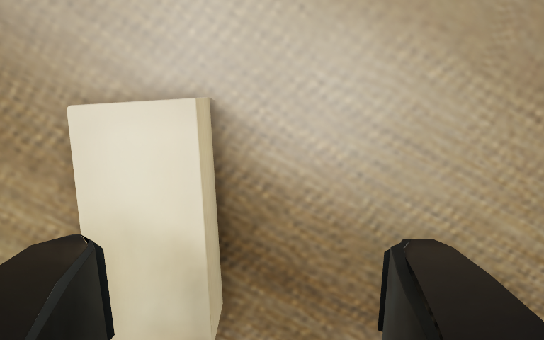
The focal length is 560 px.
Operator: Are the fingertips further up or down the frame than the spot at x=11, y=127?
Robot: down
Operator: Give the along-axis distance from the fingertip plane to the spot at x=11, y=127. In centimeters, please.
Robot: 6.1
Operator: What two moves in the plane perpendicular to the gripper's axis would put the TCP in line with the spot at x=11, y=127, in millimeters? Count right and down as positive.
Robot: -68, -12
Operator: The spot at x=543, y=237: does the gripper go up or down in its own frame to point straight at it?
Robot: down
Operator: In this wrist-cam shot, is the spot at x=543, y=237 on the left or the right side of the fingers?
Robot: right
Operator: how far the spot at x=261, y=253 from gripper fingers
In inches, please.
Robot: 2.2
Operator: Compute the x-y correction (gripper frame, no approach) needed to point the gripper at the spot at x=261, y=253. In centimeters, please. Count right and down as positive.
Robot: 0.2, 2.3
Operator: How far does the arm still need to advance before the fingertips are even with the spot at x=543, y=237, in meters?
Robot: 0.053
